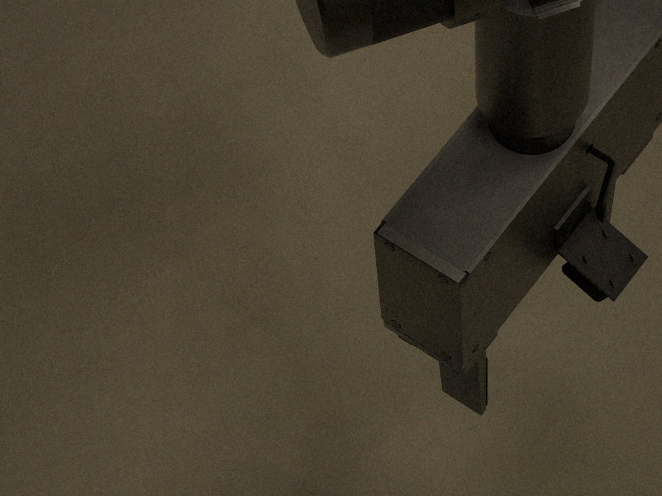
Point (417,338) lies at roughly 0.915 metres from the camera.
The depth of point (223,53) is 1.243 metres.
Relative to the camera, point (78,24) sits at a depth of 1.263 metres.
The depth of point (336,265) is 1.169 metres.
Judging by eye, point (619,387) is 1.119 metres from the camera.
The distance from the camera to point (494,183) comes out to 0.866 metres.
The scene depth at point (563,488) is 1.095 metres.
The vector from point (494,183) to point (78,24) has a length of 0.466 metres.
